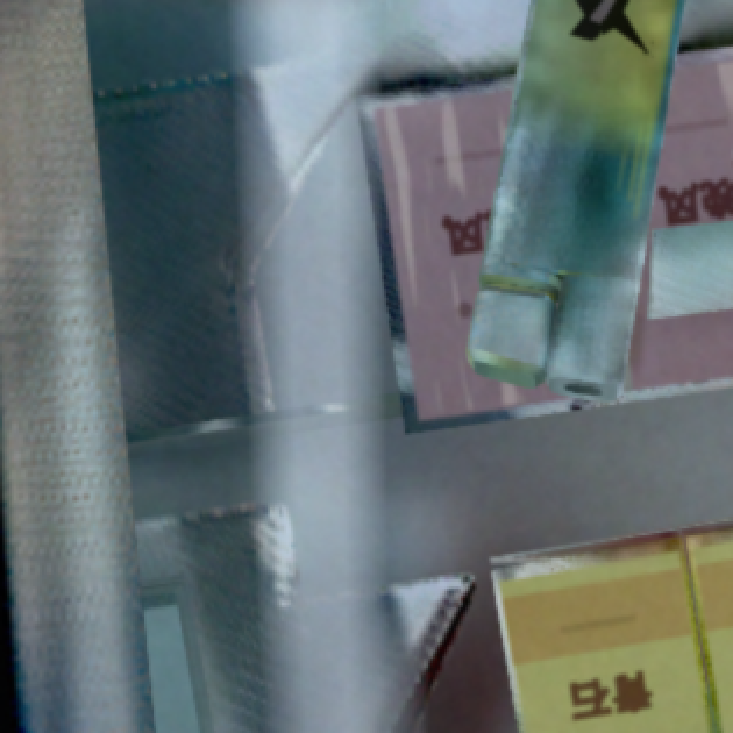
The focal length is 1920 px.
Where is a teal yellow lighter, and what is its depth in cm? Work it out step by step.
Position in the image: (552, 157)
Endpoints: (504, 140), (658, 165)
Span in pixels = √((658 − 504)² + (165 − 140)²) = 156 px
Physical span ≈ 2.3 cm
Depth = focal length × physical span / span in pixels = 1920 × 2.3 / 156 = 28.3 cm
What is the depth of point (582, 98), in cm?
28.3
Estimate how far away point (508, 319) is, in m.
0.274
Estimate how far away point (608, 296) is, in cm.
27.5
